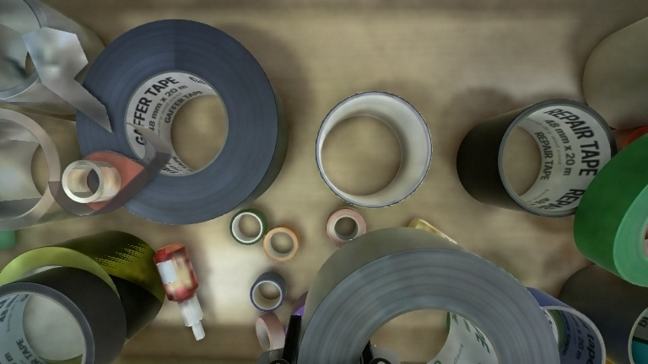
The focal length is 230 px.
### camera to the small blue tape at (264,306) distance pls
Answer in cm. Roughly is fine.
~22 centimetres

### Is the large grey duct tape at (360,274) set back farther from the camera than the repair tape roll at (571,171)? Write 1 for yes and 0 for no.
0

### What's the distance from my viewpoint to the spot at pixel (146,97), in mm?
~182 millimetres

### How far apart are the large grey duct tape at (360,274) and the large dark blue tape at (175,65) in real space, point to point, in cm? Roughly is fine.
~19 centimetres

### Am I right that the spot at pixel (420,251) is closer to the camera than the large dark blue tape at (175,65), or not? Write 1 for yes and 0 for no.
1

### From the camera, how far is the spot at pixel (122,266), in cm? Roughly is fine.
~19 centimetres

